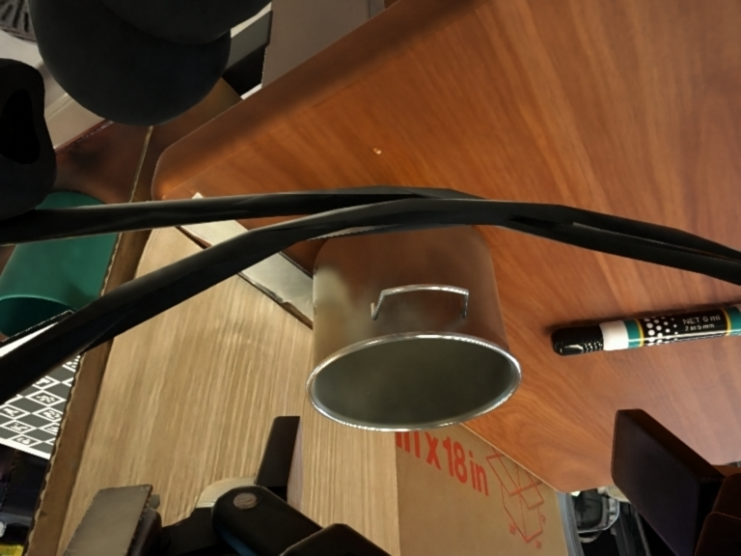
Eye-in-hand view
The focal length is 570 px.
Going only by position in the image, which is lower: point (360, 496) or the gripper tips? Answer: Point (360, 496) is lower in the image.
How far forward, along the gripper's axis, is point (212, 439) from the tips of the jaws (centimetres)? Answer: Estimated 7.4 cm.
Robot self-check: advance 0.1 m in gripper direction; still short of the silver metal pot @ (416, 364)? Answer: yes
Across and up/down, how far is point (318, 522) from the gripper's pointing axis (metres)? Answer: The sideways and vertical offset from the gripper's axis to point (318, 522) is 0.045 m left and 0.103 m down.
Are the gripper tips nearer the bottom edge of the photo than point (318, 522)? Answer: No.
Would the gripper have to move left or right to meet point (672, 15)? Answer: I'm going with right.
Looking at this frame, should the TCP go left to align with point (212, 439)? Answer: yes
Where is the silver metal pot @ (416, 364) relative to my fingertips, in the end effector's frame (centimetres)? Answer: It's 0.8 cm right, 3.1 cm down and 13.7 cm forward.
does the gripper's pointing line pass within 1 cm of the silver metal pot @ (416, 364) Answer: no
